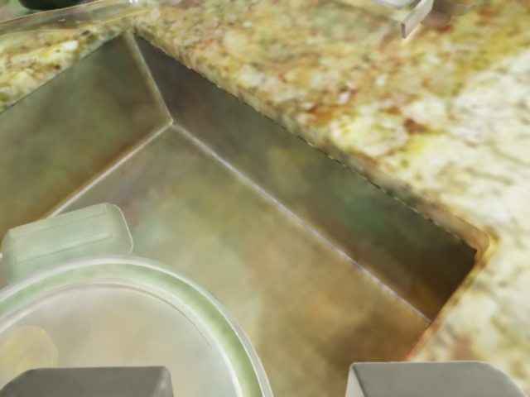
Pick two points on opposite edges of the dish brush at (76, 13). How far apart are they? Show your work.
True span ≈ 2.1 cm
Edges: (75, 5), (79, 28)
Apparent span = sqrt((79 - 75)^2 + (28 - 5)^2) = 23 px
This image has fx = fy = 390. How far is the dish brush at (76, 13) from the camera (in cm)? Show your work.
Distance = focal length * true span / apparent span = 390 * 2.1 / 23 = 35.6 cm
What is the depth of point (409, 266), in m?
0.300
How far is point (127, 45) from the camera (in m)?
0.411
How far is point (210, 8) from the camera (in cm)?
36.9
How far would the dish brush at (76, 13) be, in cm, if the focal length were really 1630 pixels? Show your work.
Distance = focal length * true span / apparent span = 1630 * 2.1 / 23 = 148.8 cm
